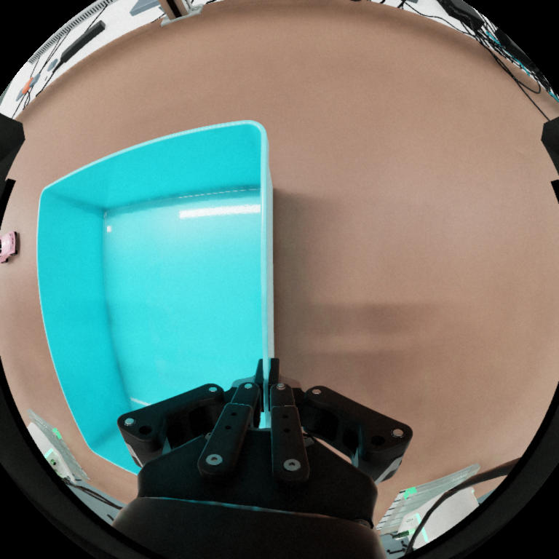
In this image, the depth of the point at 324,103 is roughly 20.9 cm.
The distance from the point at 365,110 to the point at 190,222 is 24.0 cm.
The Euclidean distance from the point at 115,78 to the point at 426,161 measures 50.6 cm.
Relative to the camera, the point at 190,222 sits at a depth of 22.5 cm.
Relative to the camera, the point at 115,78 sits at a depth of 21.4 cm.
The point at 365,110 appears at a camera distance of 20.7 cm.
